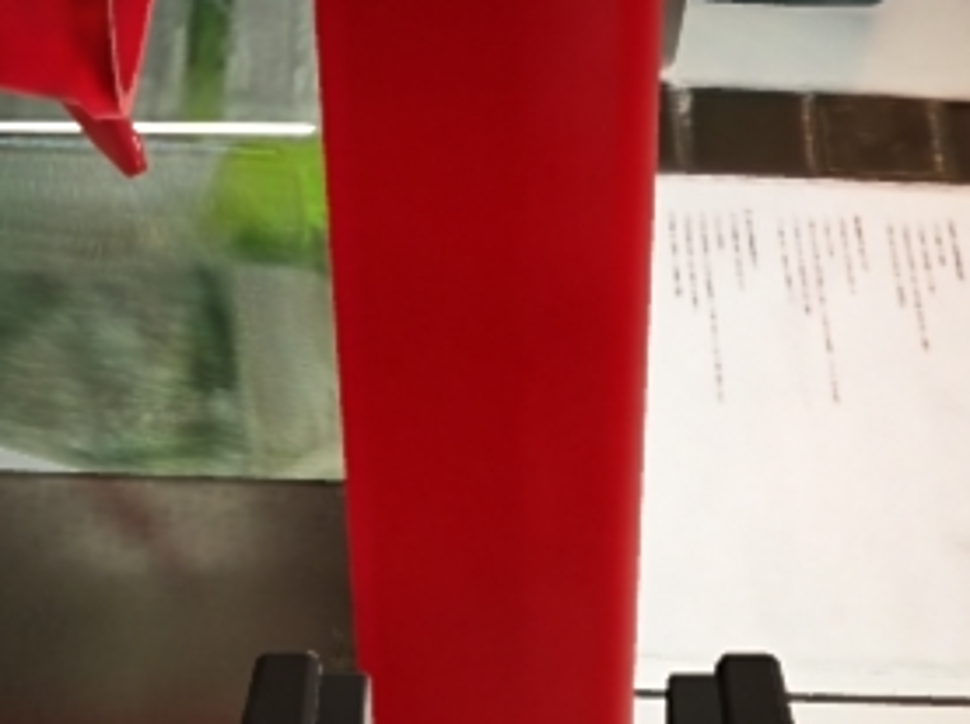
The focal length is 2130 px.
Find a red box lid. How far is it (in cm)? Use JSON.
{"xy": [481, 673], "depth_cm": 15.2}
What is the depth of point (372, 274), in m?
0.132
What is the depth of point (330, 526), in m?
0.454
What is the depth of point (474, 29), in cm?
12.2
